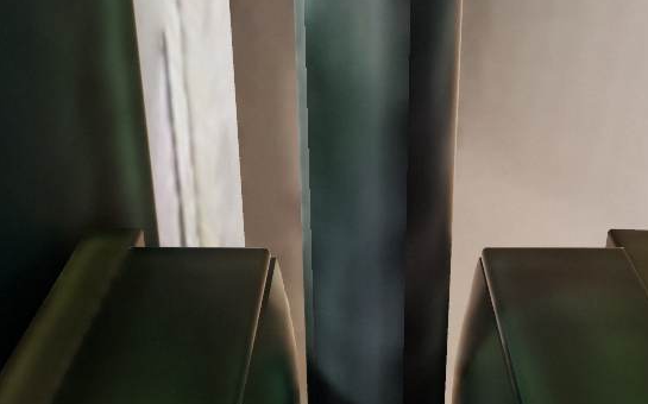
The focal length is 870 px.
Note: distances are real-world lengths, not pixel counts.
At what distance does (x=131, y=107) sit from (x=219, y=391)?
35 millimetres

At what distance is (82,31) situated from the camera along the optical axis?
7.1cm

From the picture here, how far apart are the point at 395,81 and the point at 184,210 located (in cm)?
5.1

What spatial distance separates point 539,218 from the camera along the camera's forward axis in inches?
8.57

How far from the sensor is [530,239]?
0.724 feet

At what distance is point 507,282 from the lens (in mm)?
64

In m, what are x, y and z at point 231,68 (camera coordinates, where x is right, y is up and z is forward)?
(-0.011, 0.016, 0.101)

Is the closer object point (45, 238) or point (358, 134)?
point (358, 134)

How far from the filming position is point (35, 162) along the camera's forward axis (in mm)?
68

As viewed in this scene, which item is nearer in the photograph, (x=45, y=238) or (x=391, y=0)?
(x=391, y=0)

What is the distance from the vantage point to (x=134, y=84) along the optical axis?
0.079 meters

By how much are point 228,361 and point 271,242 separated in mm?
195

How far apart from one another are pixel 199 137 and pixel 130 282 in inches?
1.35

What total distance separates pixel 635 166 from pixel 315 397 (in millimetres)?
163

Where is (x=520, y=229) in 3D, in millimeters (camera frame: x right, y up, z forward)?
(50, -7, 221)

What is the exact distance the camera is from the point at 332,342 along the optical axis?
0.187 feet

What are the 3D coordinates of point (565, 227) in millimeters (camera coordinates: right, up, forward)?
(61, -6, 216)

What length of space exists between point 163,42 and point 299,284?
0.560 feet

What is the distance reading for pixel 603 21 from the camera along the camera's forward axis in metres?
0.194

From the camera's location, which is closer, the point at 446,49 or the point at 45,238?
the point at 446,49

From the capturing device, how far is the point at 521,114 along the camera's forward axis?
20.9cm
